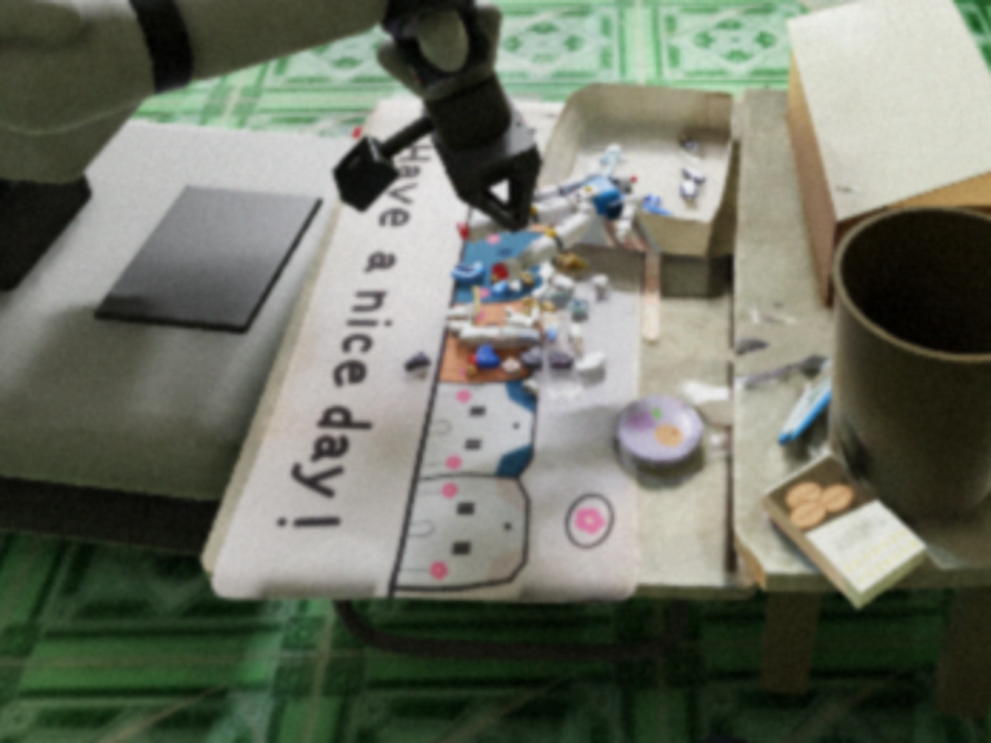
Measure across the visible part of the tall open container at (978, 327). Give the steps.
Real size ≈ 21.2 cm
Edges: (945, 517), (951, 206)
Size in the image = √((951 - 945)² + (517 - 206)²) = 311 px
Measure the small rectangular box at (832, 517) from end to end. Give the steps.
Real size ≈ 10.0 cm
Edges: (791, 476), (896, 581)
Size in the image = √((896 - 791)² + (581 - 476)²) = 148 px
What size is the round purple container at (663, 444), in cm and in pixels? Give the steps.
Real size ≈ 6.7 cm
Edges: (614, 431), (701, 431)
Size in the image = 701 - 614 = 87 px
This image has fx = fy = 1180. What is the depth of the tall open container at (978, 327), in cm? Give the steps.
Depth = focal length × real size / size in the image = 1180 × 21.2 / 311 = 80.4 cm
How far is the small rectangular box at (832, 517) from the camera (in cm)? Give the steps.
Depth = focal length × real size / size in the image = 1180 × 10.0 / 148 = 79.7 cm
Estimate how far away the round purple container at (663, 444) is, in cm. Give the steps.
Depth = focal length × real size / size in the image = 1180 × 6.7 / 87 = 90.9 cm
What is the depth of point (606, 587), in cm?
81.7
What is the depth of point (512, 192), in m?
0.929
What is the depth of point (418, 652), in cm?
102.8
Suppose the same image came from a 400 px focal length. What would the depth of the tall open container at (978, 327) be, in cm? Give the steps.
Depth = focal length × real size / size in the image = 400 × 21.2 / 311 = 27.3 cm
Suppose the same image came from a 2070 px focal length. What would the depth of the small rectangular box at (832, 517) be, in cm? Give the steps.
Depth = focal length × real size / size in the image = 2070 × 10.0 / 148 = 139.9 cm
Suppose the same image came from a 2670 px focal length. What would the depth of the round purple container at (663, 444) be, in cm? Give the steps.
Depth = focal length × real size / size in the image = 2670 × 6.7 / 87 = 205.6 cm
